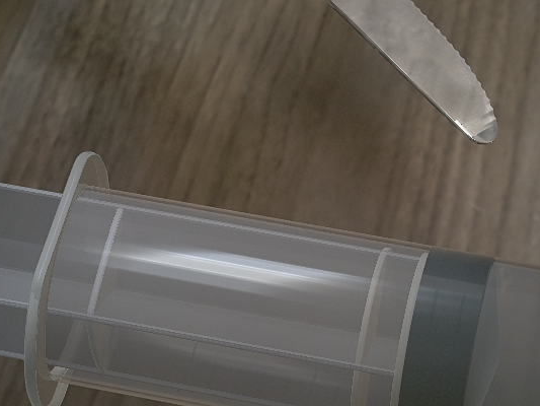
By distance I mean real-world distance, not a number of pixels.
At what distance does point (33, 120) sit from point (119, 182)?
3.3 centimetres

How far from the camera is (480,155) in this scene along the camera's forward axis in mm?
652

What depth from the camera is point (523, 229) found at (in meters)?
0.636

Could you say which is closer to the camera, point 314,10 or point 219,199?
point 219,199

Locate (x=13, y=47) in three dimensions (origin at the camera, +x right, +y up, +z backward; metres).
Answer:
(-0.071, 0.043, -0.681)

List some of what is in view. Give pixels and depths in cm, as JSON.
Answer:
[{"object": "knife", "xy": [396, 34], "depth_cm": 56.9}]

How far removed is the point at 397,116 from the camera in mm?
662

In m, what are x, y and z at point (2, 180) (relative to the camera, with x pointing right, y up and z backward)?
(-0.070, 0.006, -0.650)

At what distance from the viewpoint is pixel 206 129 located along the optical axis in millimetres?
660

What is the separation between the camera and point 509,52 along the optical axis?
0.676 metres

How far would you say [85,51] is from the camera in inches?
26.74

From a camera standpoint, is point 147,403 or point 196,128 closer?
point 147,403

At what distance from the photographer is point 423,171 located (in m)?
0.649

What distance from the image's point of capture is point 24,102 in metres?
0.668

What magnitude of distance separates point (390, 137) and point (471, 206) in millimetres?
32

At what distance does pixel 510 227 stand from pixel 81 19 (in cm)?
13.8

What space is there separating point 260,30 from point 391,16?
0.115m

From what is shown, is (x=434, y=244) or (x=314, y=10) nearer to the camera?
(x=434, y=244)
